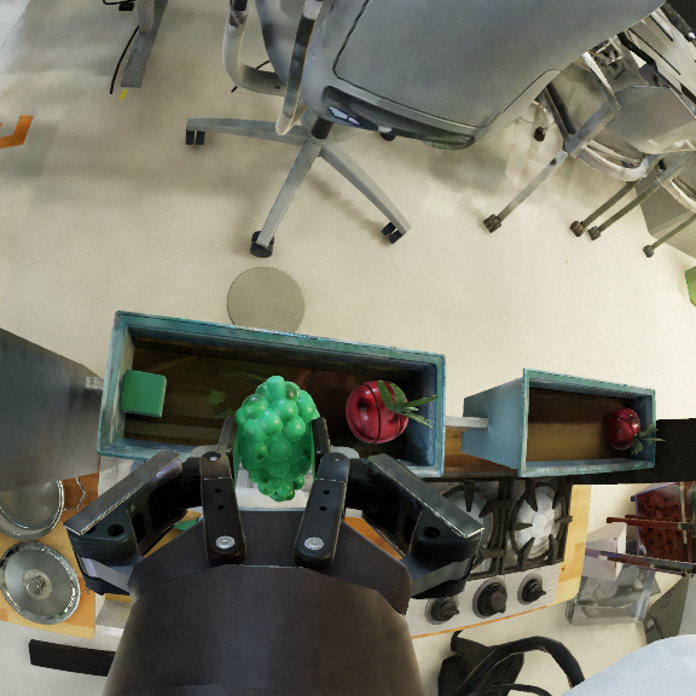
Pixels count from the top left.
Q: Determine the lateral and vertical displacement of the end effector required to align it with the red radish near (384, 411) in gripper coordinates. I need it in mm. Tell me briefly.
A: You'd move 79 millimetres right and 31 millimetres down.
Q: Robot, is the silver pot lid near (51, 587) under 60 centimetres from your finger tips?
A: yep
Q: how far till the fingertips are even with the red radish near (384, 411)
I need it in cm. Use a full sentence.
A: The forward offset of the red radish near (384, 411) from the gripper's fingertips along the approach axis is 9.2 centimetres.
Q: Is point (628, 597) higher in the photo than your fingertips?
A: Nope.
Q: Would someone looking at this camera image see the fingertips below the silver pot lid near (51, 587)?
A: Nope.
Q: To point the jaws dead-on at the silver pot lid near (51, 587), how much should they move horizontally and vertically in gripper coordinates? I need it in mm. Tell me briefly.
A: It's 249 millimetres left and 249 millimetres down.
